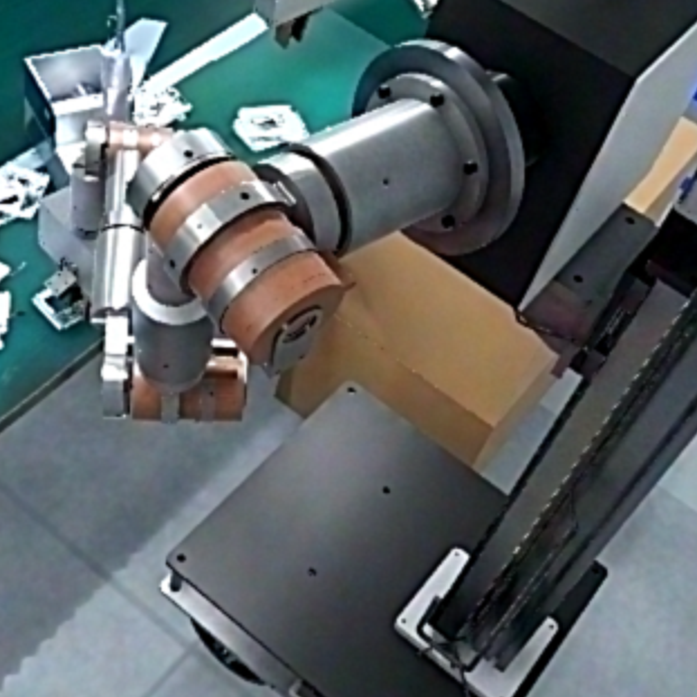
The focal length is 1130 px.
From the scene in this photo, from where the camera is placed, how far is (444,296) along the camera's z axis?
1.881 meters

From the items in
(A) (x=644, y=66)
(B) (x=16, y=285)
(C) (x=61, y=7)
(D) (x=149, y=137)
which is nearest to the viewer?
(A) (x=644, y=66)

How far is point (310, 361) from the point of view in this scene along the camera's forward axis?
220.5cm

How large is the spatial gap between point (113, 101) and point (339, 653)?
2.720 ft

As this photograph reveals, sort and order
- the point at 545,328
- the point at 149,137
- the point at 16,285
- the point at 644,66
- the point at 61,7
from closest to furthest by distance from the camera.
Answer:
the point at 644,66, the point at 545,328, the point at 149,137, the point at 16,285, the point at 61,7

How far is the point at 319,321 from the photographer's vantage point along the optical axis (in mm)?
788

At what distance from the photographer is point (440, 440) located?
210.5cm

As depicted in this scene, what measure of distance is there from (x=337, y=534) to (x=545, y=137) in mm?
934

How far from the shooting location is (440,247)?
37.19 inches

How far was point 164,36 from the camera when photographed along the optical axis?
6.332 ft

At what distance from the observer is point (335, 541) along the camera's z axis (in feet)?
5.660

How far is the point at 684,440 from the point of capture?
1.180 m

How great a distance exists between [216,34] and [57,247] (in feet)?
2.334

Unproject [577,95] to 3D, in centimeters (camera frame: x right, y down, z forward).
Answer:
(18.1, -20.1, 90.0)

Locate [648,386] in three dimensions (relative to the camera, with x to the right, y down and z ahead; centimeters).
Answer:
(30.5, 3.8, 116.7)

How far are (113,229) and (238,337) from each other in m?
0.477

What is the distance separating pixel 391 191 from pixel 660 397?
0.472m

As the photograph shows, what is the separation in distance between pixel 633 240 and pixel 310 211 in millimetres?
495

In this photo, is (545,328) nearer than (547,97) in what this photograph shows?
No

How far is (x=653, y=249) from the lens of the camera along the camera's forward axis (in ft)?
3.548

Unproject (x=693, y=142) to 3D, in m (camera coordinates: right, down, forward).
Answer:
(0.624, -0.374, 2.074)

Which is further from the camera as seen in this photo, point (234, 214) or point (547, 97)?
point (547, 97)
